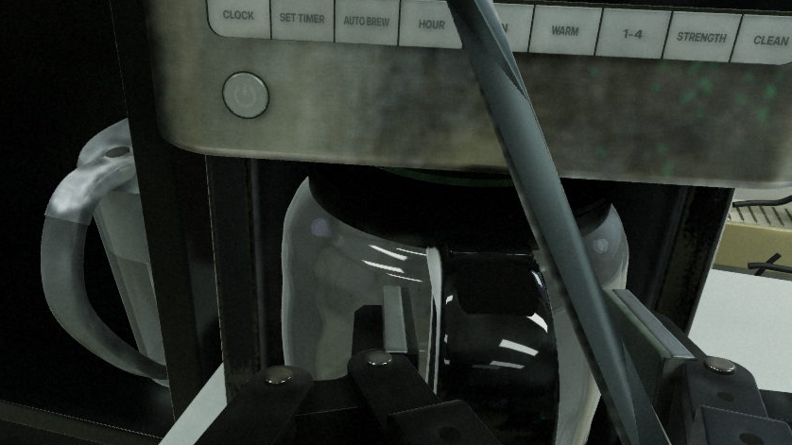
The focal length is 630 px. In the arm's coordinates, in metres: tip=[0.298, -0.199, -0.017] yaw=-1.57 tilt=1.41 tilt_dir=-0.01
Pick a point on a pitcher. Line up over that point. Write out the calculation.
Pitcher: pixel (57, 265)
Where the gripper would land: (497, 335)
Offset right in the picture ≈ -0.256 m
Offset up in the picture ≈ 0.237 m
Picture right, in the arm's axes = (cos(yaw), sin(yaw)) = (cos(-1.57), sin(-1.57)) = (0.001, -1.000)
Picture up, in the arm's axes = (-sin(yaw), cos(yaw)) = (1.000, 0.001)
Move = offset right × picture right + offset up × picture up = -0.256 × (0.001, -1.000) + 0.237 × (1.000, 0.001) = (0.237, 0.256) m
Goal = tip + move = (0.298, -0.199) + (0.237, 0.256) = (0.535, 0.057) m
Distance to move = √(0.237² + 0.256²) = 0.349 m
Already lined up (within 0.02 m)? 0.349 ≥ 0.02, so no
